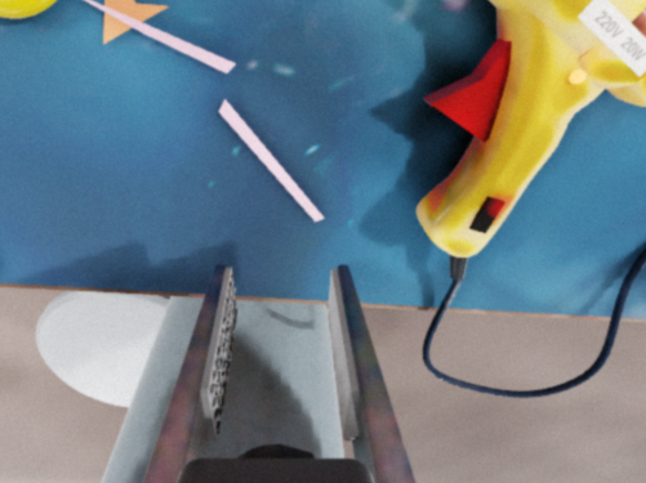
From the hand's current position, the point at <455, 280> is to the right.
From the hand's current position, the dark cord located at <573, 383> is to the right.
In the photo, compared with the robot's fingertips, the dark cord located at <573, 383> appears lower.
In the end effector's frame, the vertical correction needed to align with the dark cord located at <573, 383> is 9.2 cm down.
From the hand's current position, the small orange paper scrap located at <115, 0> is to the left.
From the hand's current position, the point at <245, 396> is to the left.
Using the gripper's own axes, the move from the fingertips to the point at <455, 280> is 8.1 cm right, 1.8 cm down and 2.6 cm forward.
